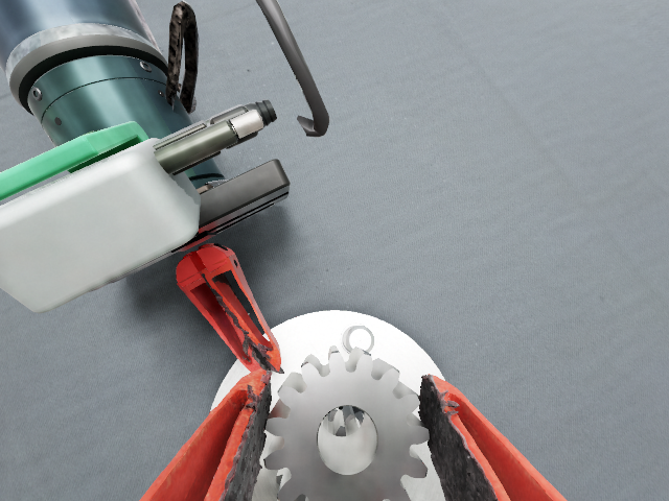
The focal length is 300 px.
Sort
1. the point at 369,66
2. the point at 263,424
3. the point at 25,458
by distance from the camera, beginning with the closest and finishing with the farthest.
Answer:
the point at 263,424 < the point at 25,458 < the point at 369,66

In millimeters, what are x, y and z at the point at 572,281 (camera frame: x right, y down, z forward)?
(151, 20, 191)

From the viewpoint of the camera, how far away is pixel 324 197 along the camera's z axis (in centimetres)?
20.2

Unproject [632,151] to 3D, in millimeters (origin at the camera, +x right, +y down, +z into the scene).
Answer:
(215, -71, 216)

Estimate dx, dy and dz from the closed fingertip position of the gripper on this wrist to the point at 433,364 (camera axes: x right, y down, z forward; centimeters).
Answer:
(5.3, 1.8, 7.7)

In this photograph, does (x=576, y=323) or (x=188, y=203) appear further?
(x=576, y=323)

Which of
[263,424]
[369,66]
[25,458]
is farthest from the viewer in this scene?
[369,66]

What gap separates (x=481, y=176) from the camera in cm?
20.8

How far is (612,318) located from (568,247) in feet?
0.161

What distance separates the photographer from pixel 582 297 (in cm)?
18.8

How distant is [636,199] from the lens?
0.676ft

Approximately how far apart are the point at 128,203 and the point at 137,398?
0.153m

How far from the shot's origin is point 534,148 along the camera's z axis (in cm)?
21.5

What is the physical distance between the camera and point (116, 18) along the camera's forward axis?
0.404 feet

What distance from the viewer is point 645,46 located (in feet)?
0.792

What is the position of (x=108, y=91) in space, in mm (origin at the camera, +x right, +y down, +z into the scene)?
(-88, -62, 117)

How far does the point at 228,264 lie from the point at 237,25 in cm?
21.2

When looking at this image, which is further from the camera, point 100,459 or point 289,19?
point 289,19

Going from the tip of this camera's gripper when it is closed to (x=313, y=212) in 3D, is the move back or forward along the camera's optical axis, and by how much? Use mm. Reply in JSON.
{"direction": "forward", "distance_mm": 107}

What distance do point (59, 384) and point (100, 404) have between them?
2.7 centimetres

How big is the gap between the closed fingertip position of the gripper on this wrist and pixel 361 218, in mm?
127

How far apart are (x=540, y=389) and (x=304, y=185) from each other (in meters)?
0.190

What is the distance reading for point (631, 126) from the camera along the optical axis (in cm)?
22.1

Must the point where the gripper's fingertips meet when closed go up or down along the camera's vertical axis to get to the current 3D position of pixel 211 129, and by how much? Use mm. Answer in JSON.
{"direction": "up", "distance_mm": 77}

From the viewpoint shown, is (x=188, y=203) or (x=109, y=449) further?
(x=109, y=449)

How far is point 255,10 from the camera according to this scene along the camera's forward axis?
0.243 m

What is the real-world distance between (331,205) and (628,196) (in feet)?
0.672
